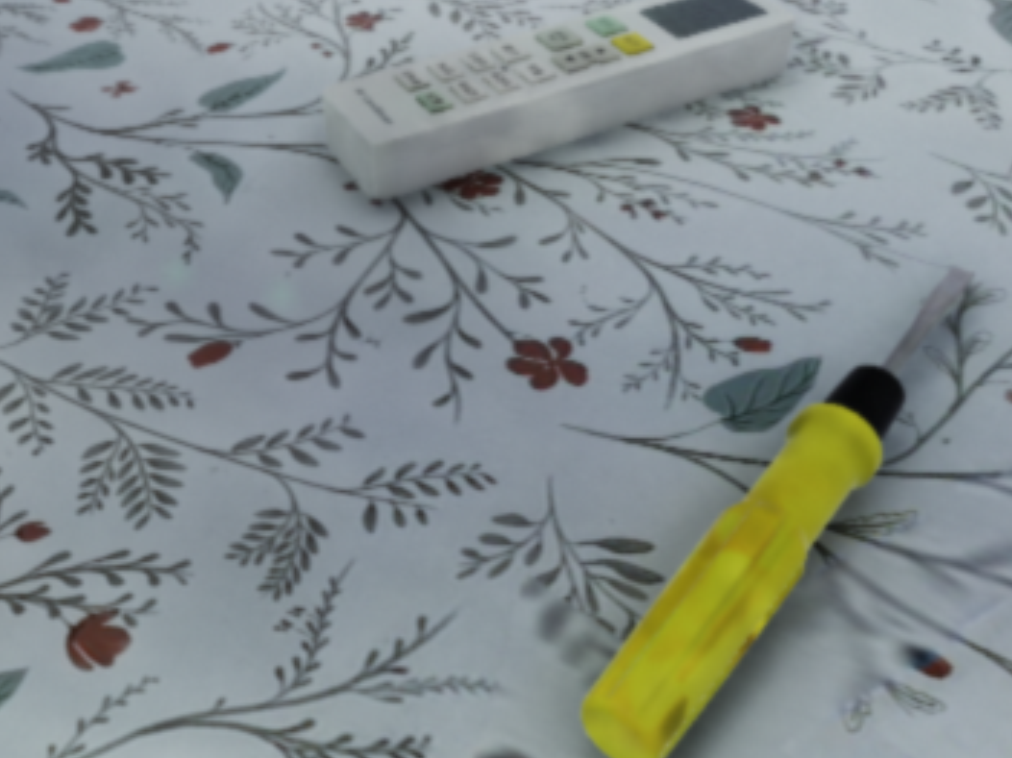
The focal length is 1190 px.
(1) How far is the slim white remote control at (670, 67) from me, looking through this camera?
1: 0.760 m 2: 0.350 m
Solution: 2
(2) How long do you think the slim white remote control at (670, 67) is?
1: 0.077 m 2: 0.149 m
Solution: 2
